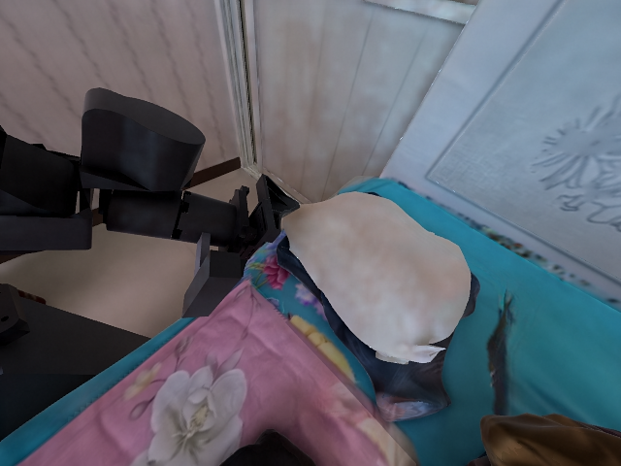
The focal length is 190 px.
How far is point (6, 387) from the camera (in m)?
0.207
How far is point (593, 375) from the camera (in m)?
0.287
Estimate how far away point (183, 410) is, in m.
0.196
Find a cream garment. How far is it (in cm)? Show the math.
Pixel: (367, 242)
Opposite edges: (332, 198), (444, 338)
Apparent size = √((444 − 332)² + (338 − 198)²) = 179 px
Physical size ≈ 23.7 cm
Distance = focal length × physical size ÷ apparent size = 190 × 23.7 ÷ 179 = 25.2 cm
